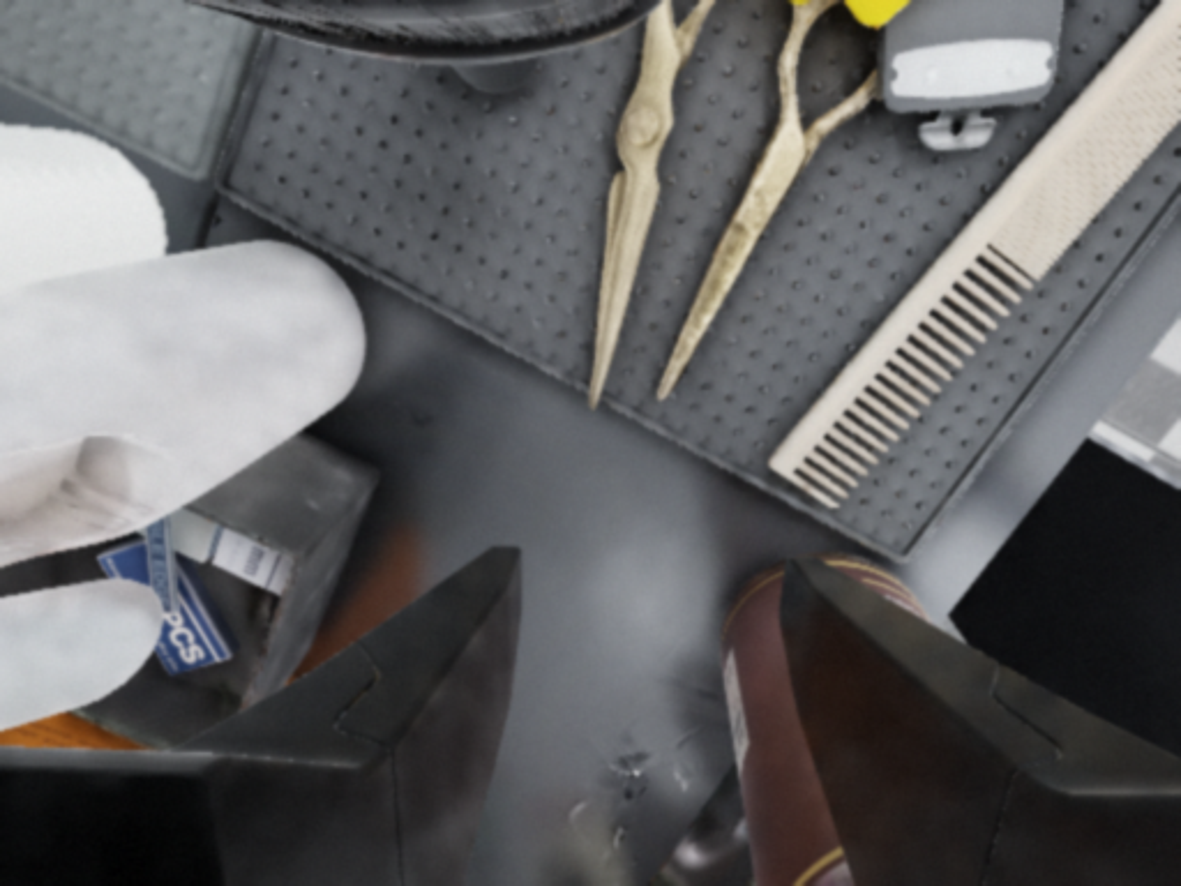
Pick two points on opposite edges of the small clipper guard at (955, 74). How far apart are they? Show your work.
Actual size ~ 4.7 cm
Edges: (876, 74), (1054, 74)
Size in the image = 1054 - 876 = 178 px
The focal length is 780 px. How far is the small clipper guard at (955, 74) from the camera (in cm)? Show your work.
Depth = focal length * actual size / size in the image = 780 * 4.7 / 178 = 20.6 cm
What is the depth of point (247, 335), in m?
0.184
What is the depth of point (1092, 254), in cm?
22.6
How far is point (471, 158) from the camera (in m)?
0.231
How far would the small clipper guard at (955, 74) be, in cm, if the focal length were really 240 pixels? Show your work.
Depth = focal length * actual size / size in the image = 240 * 4.7 / 178 = 6.3 cm
